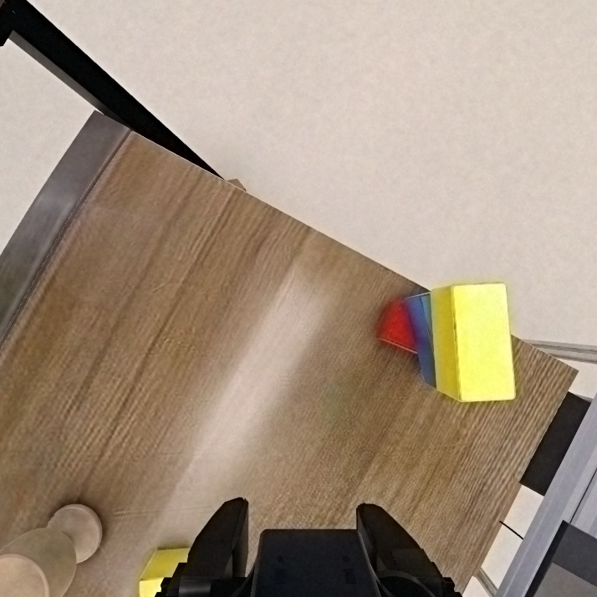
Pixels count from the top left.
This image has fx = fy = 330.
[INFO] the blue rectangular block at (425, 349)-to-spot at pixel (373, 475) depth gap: 4.2 centimetres
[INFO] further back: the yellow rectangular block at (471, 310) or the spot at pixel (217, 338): the spot at pixel (217, 338)
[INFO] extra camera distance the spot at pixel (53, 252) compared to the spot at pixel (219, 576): 15.6 centimetres
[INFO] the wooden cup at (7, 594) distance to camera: 20.2 centimetres
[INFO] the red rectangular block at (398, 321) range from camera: 22.8 centimetres
